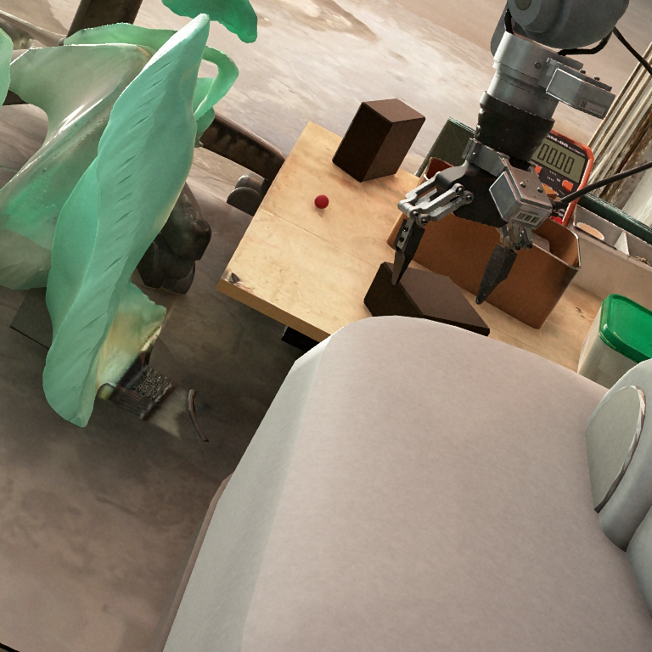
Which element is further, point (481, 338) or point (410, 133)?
point (410, 133)

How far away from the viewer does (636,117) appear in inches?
69.43

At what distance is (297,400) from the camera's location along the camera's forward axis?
77.6 cm

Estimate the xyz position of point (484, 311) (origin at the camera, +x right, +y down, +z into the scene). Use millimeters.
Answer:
(167, -16, 1348)

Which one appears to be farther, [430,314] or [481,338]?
[430,314]

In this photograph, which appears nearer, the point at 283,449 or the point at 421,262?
the point at 283,449

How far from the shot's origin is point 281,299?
45.29 inches

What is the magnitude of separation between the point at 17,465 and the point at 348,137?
670 millimetres

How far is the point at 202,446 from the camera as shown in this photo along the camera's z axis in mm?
1100

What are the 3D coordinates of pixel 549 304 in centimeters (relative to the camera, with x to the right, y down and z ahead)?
(23.8, -2.3, 135.8)

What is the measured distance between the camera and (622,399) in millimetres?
794

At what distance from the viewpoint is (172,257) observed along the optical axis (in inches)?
50.54

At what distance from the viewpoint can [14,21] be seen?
1.411 m

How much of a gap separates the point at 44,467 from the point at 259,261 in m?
0.312

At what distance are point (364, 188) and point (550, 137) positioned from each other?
0.259 m

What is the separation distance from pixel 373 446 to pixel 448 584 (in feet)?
0.367

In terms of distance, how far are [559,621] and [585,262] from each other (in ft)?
3.108

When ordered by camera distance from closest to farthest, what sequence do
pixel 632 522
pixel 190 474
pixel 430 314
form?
pixel 632 522 < pixel 190 474 < pixel 430 314

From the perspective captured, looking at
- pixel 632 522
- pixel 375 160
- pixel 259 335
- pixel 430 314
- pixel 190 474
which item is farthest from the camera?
pixel 375 160

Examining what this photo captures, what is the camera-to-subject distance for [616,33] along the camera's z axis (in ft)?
4.043

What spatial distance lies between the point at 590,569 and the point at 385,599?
0.153 m

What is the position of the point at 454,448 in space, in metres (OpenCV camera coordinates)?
(0.074, 0.071, 0.736)

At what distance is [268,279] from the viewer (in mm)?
1172
